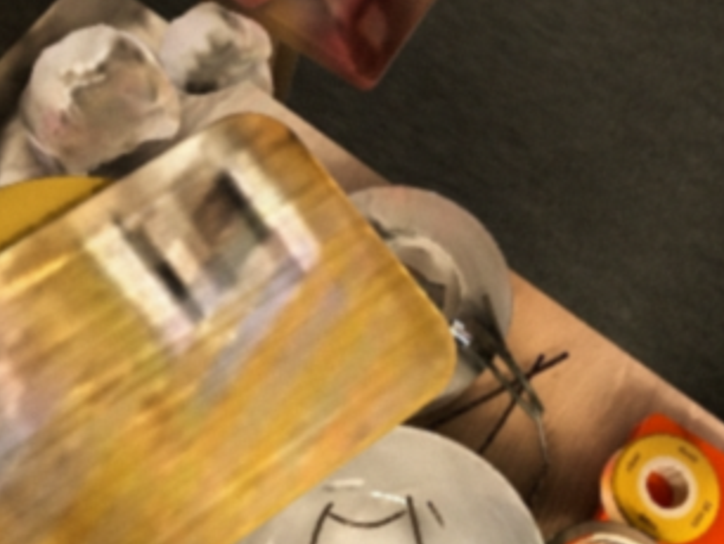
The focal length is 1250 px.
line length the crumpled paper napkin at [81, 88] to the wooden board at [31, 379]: 34.5 centimeters
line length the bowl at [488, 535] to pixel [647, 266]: 123.6 centimeters
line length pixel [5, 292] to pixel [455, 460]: 33.5 centimeters
